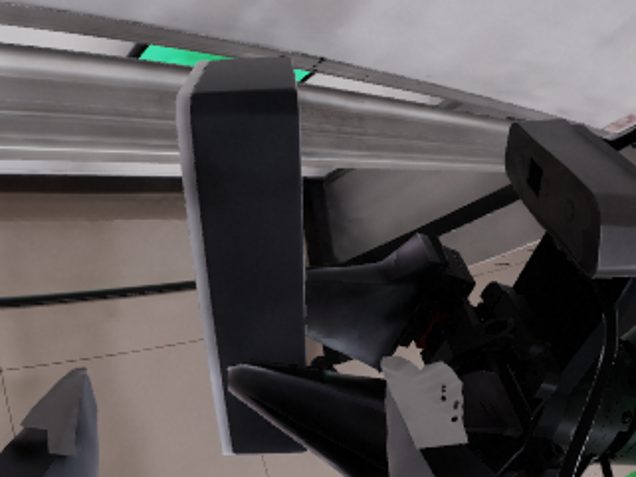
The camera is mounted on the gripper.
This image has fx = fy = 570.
Could you tell me how far apart pixel [86, 119] and the eraser located at [260, 242] really are?
=> roughly 22.3 cm
Guess how far the eraser located at [260, 242] is from the lens.
=> roughly 14.2 cm
How far away does pixel [60, 396] sit from the point where this was shot?
=> roughly 8.4 cm
Please tell me the depth of pixel [86, 119] as seen from the camera.
=> roughly 31.4 cm
